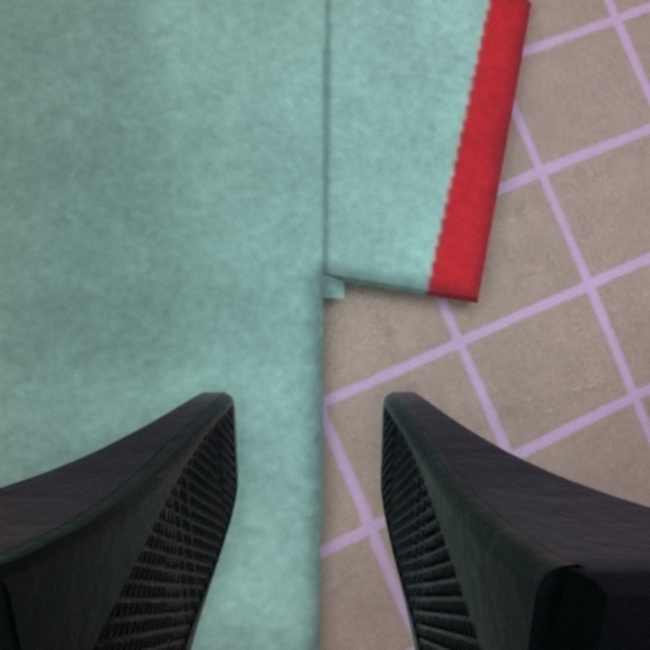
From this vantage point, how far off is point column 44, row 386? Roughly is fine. Around 13 cm
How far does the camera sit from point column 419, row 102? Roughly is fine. Around 15 cm
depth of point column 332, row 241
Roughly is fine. Around 14 cm
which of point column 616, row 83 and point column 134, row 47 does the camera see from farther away Point column 616, row 83
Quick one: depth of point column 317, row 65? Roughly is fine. Around 14 cm
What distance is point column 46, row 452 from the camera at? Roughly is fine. Around 13 cm
